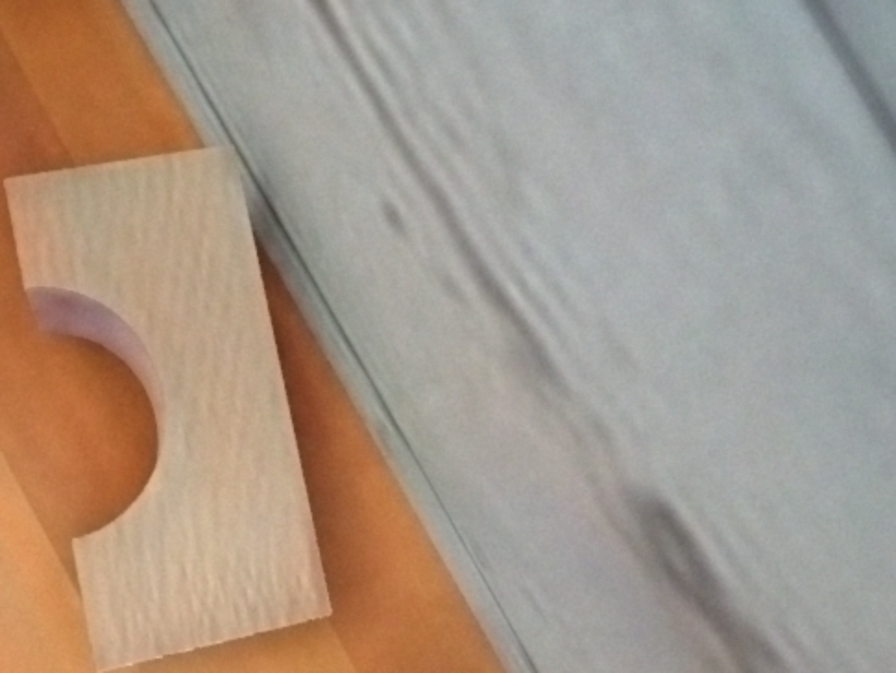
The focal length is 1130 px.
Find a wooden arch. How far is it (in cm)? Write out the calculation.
Location: (218, 568)
Endpoints: (123, 161), (213, 643)
Size in pixels = √((213 − 123)² + (643 − 161)²) = 490 px
True size ≈ 6.0 cm
Depth = focal length × true size ÷ size in pixels = 1130 × 6.0 ÷ 490 = 13.8 cm
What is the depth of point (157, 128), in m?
0.172
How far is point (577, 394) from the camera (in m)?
0.099
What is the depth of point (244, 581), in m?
0.136
